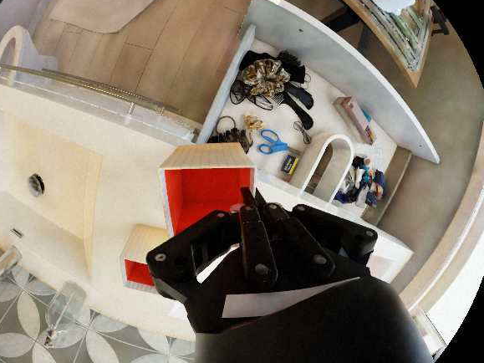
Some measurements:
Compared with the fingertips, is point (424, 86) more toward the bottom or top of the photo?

top

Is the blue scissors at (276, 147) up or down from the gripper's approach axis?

down

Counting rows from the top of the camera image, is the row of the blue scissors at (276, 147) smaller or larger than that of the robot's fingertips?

smaller

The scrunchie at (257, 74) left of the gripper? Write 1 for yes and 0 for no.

0

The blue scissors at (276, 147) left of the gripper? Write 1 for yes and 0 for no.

0

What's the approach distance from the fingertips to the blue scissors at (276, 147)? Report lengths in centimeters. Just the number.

34.6

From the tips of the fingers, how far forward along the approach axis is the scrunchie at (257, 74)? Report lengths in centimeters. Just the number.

28.5

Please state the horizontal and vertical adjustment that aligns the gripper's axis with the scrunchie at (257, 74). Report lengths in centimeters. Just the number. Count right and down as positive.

6.8, -16.0

